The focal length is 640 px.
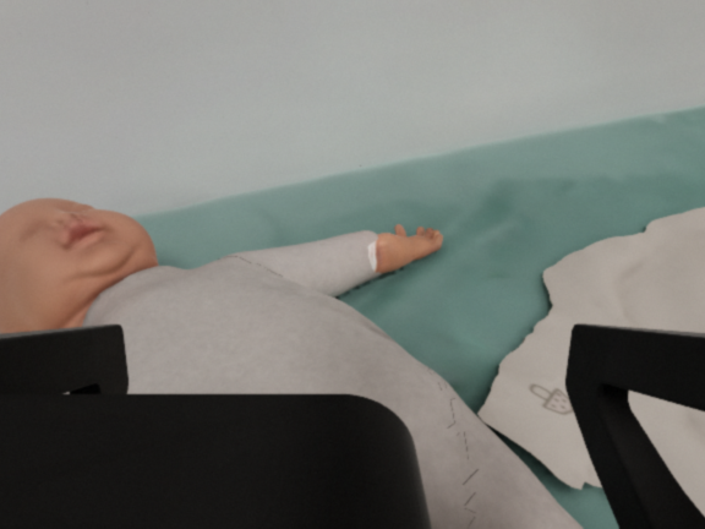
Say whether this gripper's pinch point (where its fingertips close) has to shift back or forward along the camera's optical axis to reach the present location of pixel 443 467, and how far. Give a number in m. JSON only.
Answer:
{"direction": "forward", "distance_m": 0.150}

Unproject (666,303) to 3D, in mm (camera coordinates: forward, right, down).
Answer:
(465, 223, 27)

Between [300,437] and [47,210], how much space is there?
378 mm

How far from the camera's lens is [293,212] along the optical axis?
56.6 centimetres

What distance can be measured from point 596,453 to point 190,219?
0.48 meters

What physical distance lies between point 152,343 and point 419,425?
0.13 m

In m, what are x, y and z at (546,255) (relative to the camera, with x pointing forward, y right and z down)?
(0.518, 0.155, -0.007)

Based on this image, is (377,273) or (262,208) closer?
(377,273)

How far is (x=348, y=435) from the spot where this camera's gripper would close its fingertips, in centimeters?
8.7

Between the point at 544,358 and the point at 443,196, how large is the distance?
213 mm

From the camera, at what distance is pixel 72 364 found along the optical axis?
0.10 metres

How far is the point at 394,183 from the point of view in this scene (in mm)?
606

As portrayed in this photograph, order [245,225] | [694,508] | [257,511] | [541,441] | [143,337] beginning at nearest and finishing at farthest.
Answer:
[257,511] → [694,508] → [143,337] → [541,441] → [245,225]

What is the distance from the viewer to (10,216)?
0.38 metres

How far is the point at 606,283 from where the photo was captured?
47.1cm

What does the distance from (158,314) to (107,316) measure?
0.03m

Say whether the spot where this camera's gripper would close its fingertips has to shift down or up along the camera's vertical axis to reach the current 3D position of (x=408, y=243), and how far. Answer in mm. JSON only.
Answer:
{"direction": "up", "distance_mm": 35}

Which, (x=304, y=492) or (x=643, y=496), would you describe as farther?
(x=643, y=496)

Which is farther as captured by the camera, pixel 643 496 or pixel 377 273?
pixel 377 273

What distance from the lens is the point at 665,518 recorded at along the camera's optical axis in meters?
0.10

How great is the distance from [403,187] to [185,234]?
203 millimetres

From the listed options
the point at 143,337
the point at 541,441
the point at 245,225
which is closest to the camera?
the point at 143,337

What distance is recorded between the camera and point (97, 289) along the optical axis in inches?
13.86

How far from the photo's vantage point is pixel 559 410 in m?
0.38

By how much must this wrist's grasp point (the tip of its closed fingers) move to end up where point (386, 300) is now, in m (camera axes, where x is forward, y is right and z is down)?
(0.341, 0.026, 0.008)

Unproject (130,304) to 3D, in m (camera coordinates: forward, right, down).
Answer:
(0.328, -0.115, 0.020)

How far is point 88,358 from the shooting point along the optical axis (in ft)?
0.36
